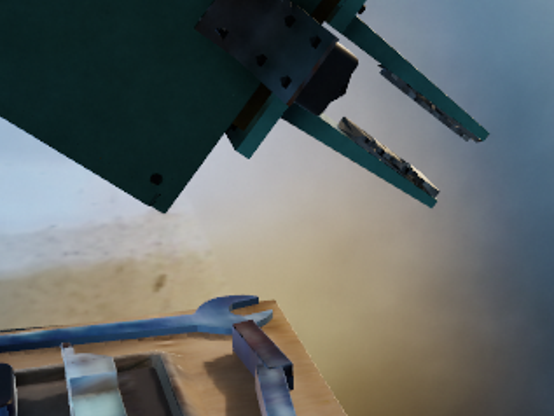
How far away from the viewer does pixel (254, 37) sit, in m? 0.371 metres
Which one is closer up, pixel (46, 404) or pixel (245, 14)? pixel (245, 14)
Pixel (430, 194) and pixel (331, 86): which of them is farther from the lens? pixel (430, 194)
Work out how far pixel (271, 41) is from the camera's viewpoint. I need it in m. 0.365 metres
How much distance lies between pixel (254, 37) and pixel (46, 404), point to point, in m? 0.280 metres
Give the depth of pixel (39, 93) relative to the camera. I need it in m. 0.367 metres
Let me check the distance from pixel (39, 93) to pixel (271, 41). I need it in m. 0.079 metres
